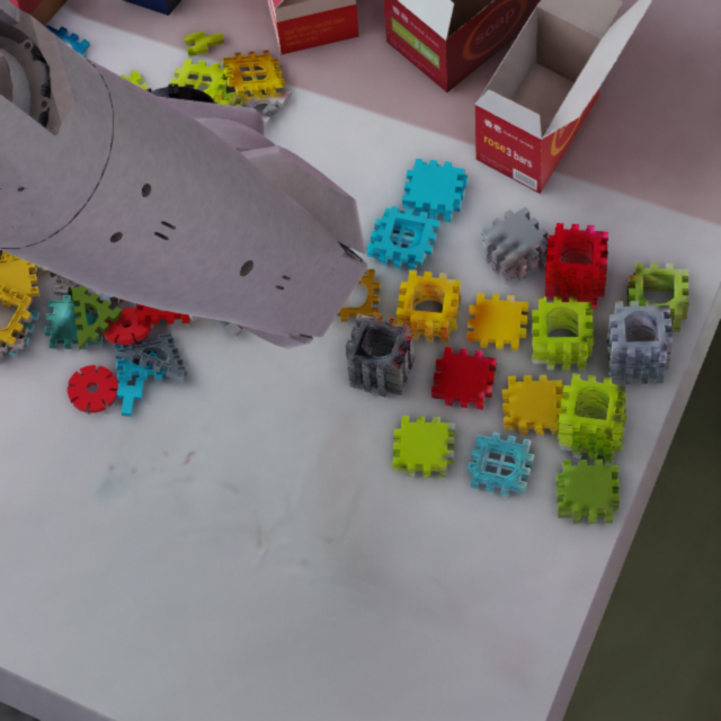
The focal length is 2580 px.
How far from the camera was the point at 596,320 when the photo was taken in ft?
7.372

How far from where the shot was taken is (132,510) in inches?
85.77

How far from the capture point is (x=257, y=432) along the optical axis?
220.9 centimetres

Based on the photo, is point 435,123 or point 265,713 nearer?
point 265,713

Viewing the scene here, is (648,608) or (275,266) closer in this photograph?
(275,266)

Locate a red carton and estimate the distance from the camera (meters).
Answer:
(554, 71), 2.373 meters

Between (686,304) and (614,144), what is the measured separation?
193 mm

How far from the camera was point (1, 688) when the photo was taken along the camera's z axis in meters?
2.162

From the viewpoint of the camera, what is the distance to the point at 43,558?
7.090ft

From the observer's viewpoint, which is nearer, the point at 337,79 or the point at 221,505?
the point at 221,505

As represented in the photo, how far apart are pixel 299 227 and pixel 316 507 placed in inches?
26.57

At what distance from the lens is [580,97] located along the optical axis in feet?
7.271

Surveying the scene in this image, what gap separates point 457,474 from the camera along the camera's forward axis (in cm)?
218.1

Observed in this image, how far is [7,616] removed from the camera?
2.137 meters

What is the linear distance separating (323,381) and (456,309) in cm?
13.1

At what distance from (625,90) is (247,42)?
355 millimetres

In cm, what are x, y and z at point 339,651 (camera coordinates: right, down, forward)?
(-1.7, 23.8, 210.8)

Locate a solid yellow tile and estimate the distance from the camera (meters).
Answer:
(490, 319), 2.245 meters

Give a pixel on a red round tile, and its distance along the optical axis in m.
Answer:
[104, 383], 2.232 m

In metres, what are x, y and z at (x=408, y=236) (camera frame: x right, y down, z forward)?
(0.042, -0.110, 2.283)
